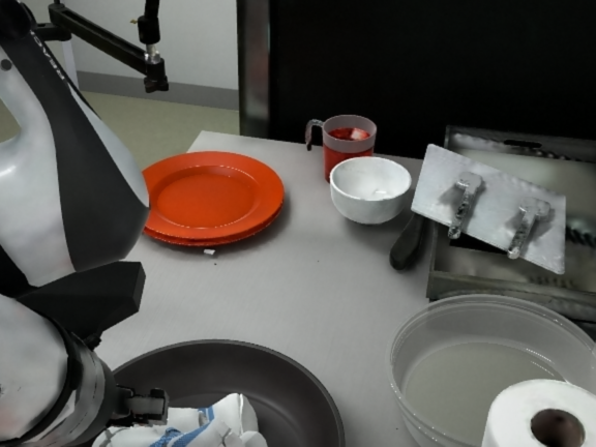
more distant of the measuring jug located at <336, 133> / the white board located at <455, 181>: the measuring jug
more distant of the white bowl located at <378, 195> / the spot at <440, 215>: the white bowl located at <378, 195>
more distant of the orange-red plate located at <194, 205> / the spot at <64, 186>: the orange-red plate located at <194, 205>
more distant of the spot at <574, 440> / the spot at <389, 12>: the spot at <389, 12>
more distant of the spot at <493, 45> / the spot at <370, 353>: the spot at <493, 45>
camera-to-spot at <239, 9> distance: 1.46 m
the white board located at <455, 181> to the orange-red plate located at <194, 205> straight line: 0.43 m
